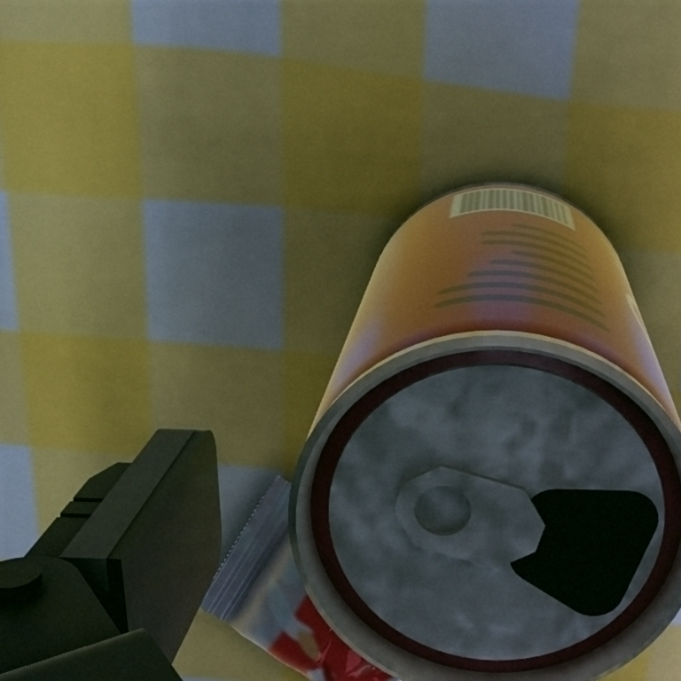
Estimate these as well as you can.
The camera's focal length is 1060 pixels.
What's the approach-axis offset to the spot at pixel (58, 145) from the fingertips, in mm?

62

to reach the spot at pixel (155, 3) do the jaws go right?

no

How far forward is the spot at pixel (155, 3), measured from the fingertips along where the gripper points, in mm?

62

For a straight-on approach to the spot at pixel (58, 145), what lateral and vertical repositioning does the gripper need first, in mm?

85 left and 39 up

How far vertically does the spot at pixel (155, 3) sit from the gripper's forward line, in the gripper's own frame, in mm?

65 up

